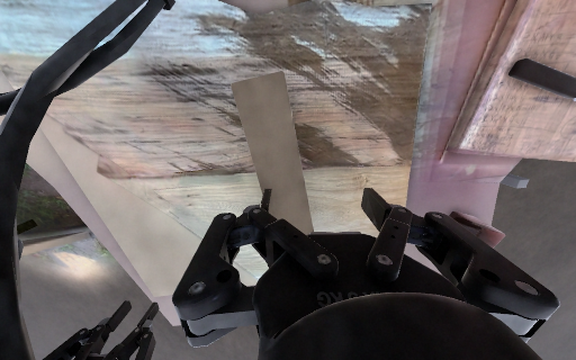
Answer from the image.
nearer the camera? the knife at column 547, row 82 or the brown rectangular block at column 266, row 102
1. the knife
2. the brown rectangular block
2

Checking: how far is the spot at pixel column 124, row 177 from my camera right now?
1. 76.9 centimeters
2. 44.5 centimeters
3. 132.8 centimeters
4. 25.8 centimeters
4

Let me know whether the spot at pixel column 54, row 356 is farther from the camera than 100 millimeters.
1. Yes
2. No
1

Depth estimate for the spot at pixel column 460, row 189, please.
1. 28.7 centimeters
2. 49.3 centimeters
1

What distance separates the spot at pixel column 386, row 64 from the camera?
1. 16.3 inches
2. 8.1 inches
2

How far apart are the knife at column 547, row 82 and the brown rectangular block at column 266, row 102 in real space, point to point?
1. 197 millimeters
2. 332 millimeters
2

